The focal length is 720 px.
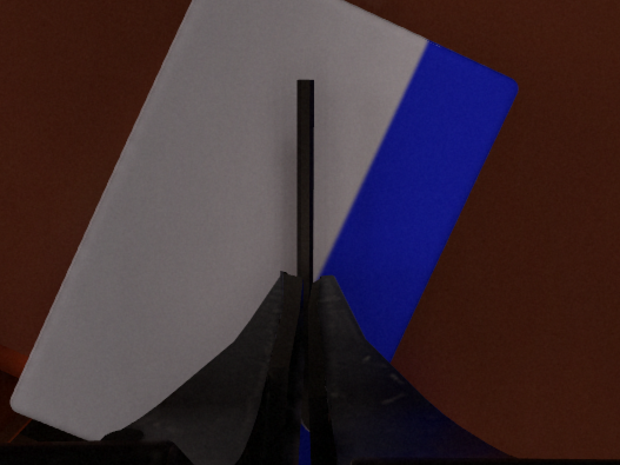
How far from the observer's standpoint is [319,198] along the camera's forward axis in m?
0.170

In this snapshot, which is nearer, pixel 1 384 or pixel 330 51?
pixel 330 51

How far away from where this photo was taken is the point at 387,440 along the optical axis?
0.075 meters

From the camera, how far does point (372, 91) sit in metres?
0.170

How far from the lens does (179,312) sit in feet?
0.558

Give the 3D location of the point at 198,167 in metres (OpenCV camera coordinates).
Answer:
(-0.026, -0.015, 0.169)

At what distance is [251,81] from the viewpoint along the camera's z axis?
0.552 ft

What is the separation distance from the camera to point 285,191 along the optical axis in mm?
170

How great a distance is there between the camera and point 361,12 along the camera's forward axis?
16.9 centimetres

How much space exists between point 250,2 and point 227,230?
53 mm

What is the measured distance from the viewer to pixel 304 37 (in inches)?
6.63

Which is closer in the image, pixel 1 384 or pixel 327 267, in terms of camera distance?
pixel 327 267

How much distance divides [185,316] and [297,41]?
69 millimetres

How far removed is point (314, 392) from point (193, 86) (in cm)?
9.6

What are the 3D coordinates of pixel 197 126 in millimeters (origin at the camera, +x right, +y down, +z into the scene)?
(-26, -25, 168)

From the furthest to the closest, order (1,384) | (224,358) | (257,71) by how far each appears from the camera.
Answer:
(1,384)
(257,71)
(224,358)

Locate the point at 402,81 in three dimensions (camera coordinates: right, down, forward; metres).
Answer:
(0.022, -0.035, 0.170)

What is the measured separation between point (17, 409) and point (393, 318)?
9.1cm

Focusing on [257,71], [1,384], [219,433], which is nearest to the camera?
[219,433]

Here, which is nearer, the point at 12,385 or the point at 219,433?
the point at 219,433

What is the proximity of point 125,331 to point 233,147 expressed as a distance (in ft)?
0.163

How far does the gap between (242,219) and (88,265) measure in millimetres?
37

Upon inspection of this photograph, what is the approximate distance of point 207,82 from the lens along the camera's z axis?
0.551ft
